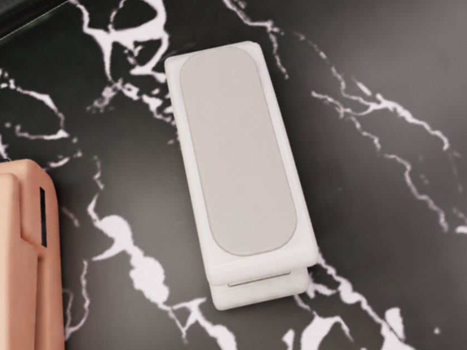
<question>Length of the white grey stapler at (254,213) (longest side)? Report lengths in centimetres. No need to be exact. Just the number.</question>
<answer>6</answer>
<question>i wonder if the white grey stapler at (254,213) is wider than 5 cm
Write 1 for yes and 0 for no.</question>
<answer>0</answer>
